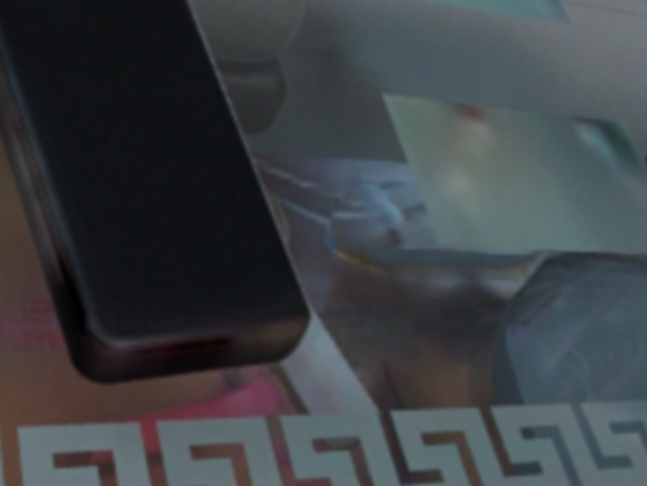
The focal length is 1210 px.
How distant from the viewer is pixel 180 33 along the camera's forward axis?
16.75 inches

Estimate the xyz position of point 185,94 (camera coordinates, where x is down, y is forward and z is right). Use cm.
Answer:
(-4.9, 40.5, -4.5)

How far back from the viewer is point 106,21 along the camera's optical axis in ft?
1.365

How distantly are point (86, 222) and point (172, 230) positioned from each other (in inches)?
0.96

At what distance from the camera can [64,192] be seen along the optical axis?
358mm

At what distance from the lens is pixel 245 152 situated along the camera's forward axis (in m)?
0.396

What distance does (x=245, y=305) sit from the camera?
1.158 ft

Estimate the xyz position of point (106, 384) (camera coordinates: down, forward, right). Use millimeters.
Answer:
(38, 338, -57)

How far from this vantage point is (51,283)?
347mm

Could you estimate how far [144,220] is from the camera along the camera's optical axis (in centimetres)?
36.2

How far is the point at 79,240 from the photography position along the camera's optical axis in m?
0.348

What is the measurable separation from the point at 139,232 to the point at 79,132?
41mm

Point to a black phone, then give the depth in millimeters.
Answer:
[101,107], 387 millimeters

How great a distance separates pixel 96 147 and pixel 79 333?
0.224 feet

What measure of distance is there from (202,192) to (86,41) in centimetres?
7.0
